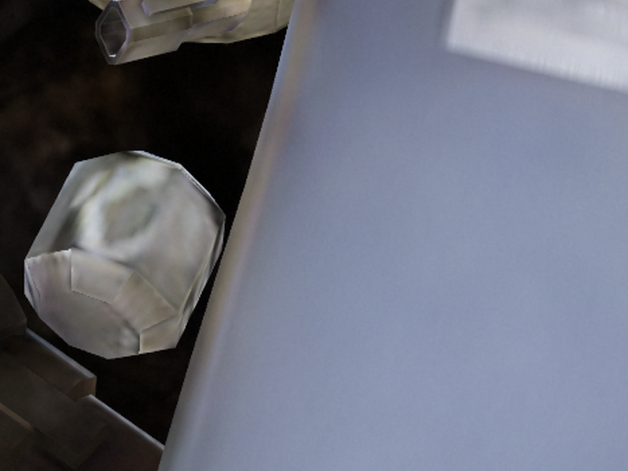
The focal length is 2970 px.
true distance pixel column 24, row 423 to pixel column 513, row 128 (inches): 7.7
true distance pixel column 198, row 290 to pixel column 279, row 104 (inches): 7.7
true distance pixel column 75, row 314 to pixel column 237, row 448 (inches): 8.5
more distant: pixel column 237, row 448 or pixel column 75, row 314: pixel column 75, row 314
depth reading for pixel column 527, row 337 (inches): 12.4
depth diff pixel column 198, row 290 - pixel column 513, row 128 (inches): 7.4
